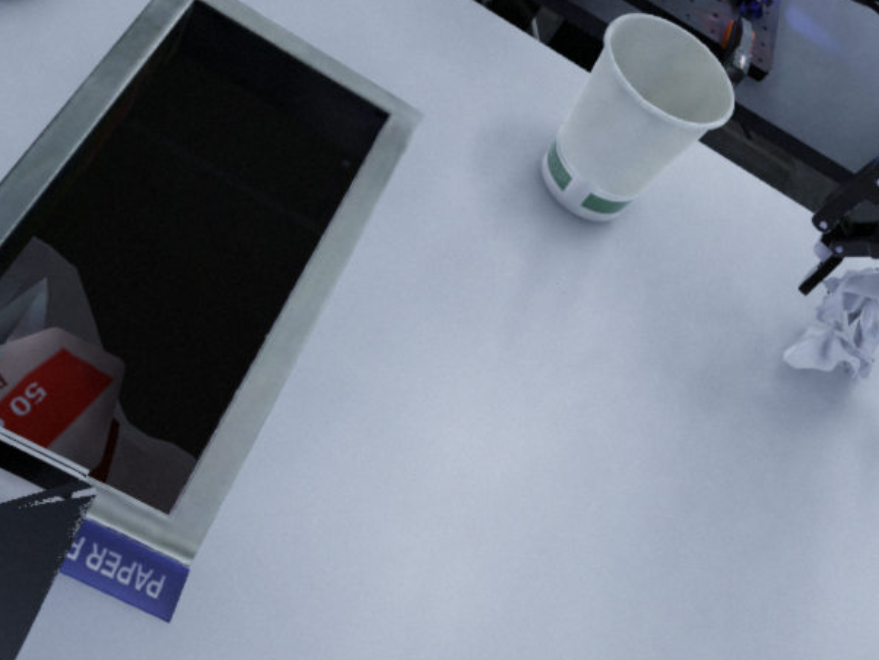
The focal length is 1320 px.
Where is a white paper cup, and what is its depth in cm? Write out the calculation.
Location: (638, 100)
Edges: (596, 220), (688, 32)
Size in pixels = √((688 - 596)² + (220 - 32)²) = 209 px
Physical size ≈ 12.7 cm
Distance from the camera = focal length × physical size / size in pixels = 1320 × 12.7 / 209 = 80.2 cm
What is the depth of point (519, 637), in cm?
64.5
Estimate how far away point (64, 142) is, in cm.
66.4
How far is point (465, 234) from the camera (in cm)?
77.3
